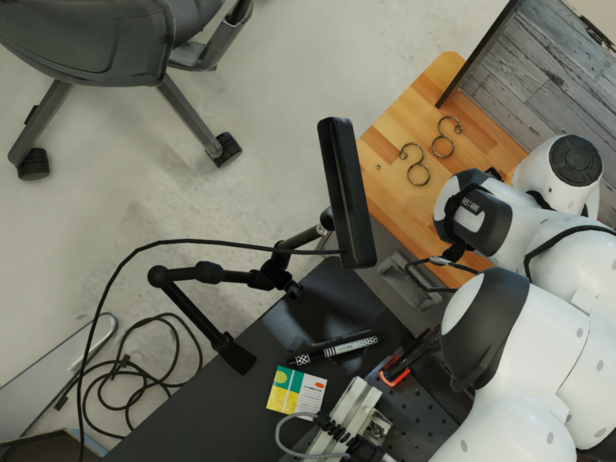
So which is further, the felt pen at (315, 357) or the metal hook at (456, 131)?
the metal hook

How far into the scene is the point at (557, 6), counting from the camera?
1.34 m

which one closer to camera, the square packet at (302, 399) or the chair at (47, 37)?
the square packet

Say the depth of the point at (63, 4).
1.50 m

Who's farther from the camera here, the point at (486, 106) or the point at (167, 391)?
the point at (167, 391)

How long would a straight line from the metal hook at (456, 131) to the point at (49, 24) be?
0.65 m

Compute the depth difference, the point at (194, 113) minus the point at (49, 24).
0.51 m

